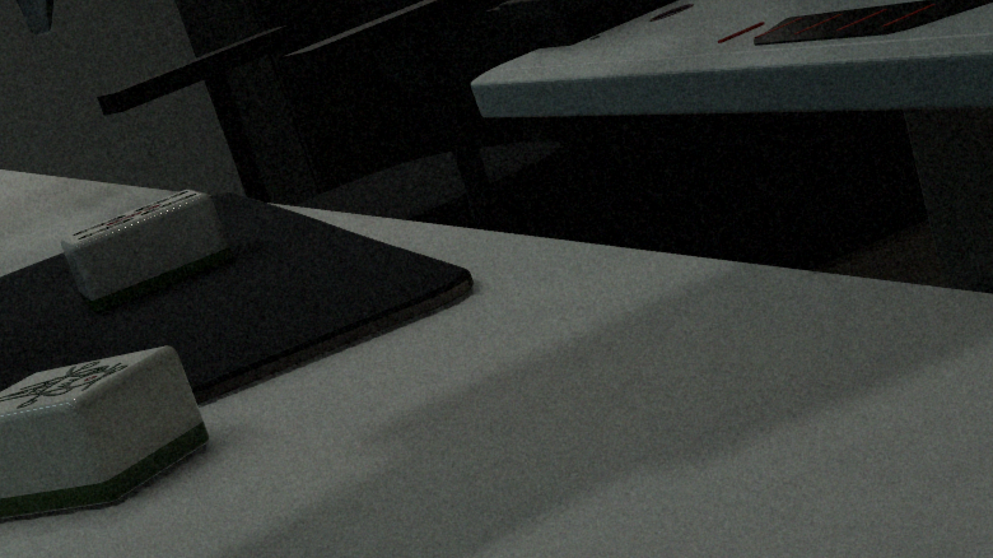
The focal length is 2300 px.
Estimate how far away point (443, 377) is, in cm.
45.8
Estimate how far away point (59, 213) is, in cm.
105.7
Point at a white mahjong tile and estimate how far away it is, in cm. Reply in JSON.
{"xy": [141, 238], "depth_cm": 67.1}
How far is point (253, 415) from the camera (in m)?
0.487
